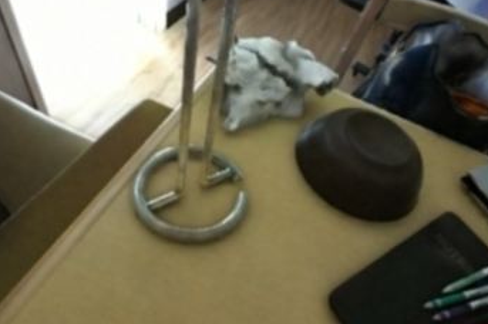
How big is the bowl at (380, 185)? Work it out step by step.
Actual size ~ 18.3 cm
Edge pixels: (299, 132), (419, 192)
Size in pixels = sqrt((419 - 299)**2 + (192 - 132)**2) = 134 px
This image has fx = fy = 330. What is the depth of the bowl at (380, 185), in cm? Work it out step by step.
Distance = focal length * actual size / size in pixels = 330 * 18.3 / 134 = 45.1 cm
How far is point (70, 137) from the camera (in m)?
0.797
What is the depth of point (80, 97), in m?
1.478
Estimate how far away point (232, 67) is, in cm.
47.6
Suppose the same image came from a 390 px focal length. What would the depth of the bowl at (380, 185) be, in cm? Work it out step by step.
Distance = focal length * actual size / size in pixels = 390 * 18.3 / 134 = 53.3 cm
